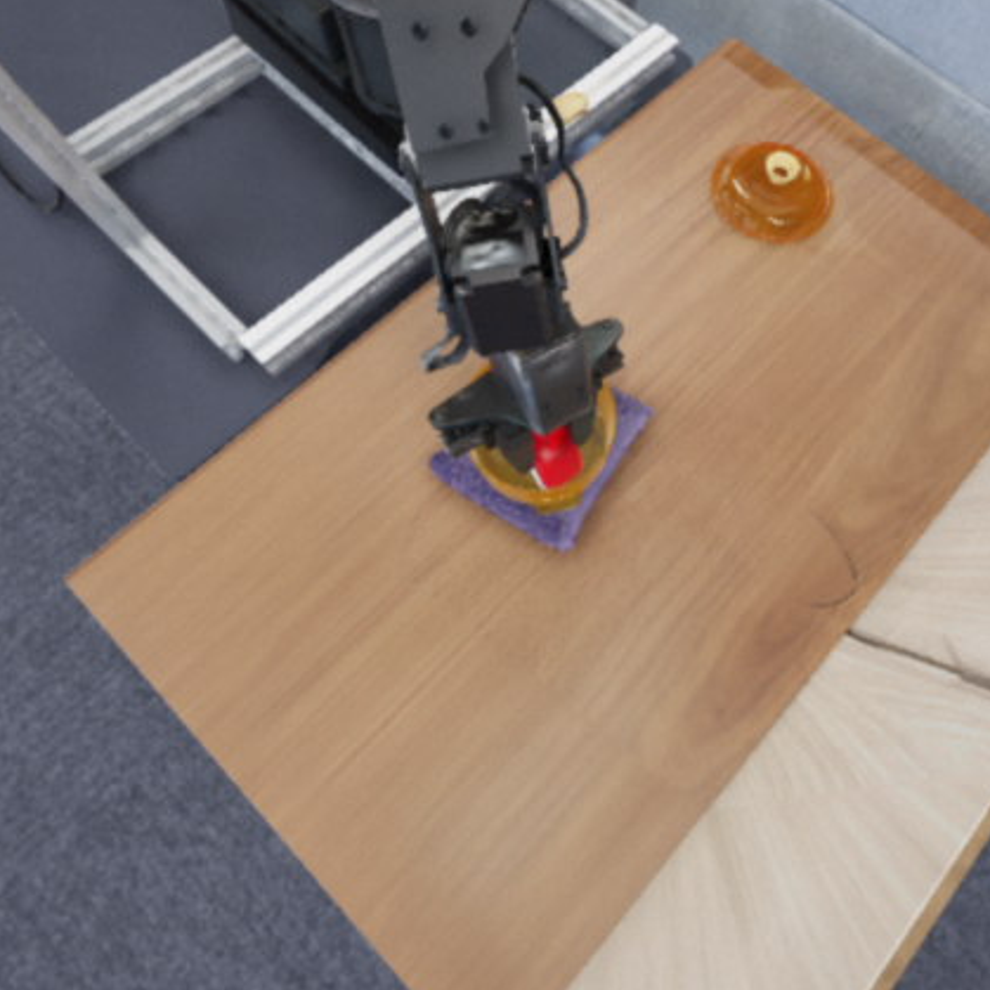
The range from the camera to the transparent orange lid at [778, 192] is 43.4 centimeters.
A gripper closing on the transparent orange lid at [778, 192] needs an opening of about 8.6 centimeters.
